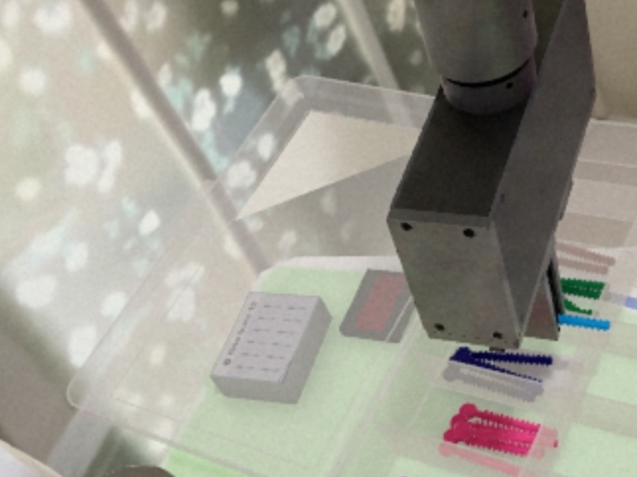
Query: Distance of point (466, 97) from camera < 1100 mm? Return a boolean.
Result: true
Query: Is it point (164, 476) or point (421, 146) that's farther from the camera?
Result: point (164, 476)
Query: For this image, determine the depth of point (519, 336).
Result: approximately 508 mm
Query: depth of point (432, 276)
Result: approximately 489 mm
Query: Measure point (421, 146) to point (164, 476), straight line.
Result: approximately 255 mm
